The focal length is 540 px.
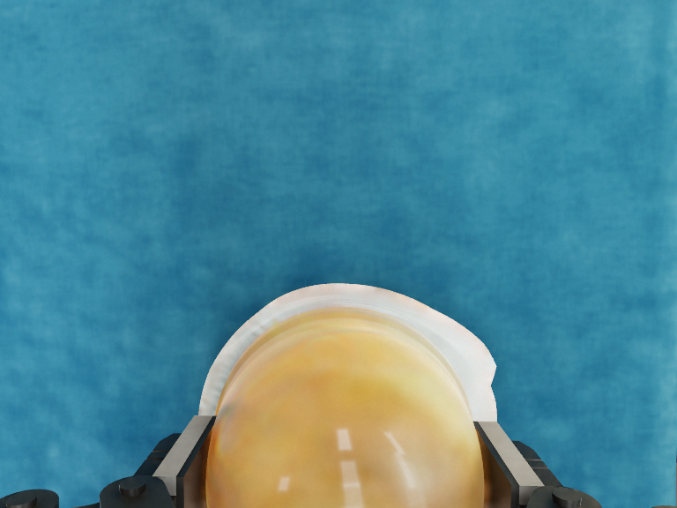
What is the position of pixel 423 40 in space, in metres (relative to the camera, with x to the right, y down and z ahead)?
(0.030, -0.076, 0.195)

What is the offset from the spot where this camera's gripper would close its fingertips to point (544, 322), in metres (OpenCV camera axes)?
(0.074, -0.029, 0.055)

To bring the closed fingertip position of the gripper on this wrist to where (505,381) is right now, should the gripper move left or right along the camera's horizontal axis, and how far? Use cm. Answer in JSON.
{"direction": "right", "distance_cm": 6.1}

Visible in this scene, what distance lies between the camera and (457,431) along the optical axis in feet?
0.401

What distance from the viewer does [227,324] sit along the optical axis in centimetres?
20.2

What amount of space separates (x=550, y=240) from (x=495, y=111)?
5.1 centimetres

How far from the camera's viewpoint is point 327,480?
10.6cm

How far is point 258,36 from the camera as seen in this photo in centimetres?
19.5

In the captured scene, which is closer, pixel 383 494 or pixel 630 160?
pixel 383 494

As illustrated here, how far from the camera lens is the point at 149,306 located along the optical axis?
0.202 meters

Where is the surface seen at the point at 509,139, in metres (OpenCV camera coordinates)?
(0.061, -0.041, 0.197)

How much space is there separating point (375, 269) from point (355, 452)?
3.91 inches

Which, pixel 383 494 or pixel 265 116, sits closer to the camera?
pixel 383 494

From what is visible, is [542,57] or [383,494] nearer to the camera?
[383,494]

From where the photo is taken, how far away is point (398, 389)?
120mm

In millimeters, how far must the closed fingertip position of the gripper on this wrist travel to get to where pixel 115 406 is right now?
104

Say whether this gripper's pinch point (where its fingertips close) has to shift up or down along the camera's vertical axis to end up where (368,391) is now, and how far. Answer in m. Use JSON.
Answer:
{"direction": "up", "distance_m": 0.025}

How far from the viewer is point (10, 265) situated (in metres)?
0.201

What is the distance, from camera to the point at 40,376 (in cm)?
20.4

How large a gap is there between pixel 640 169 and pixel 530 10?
0.069 metres

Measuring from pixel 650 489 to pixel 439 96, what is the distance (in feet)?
0.542

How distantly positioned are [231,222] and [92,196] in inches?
2.10

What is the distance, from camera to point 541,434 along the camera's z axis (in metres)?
0.205

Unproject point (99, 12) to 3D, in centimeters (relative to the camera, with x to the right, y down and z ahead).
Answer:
(-8.7, -8.8, 19.4)
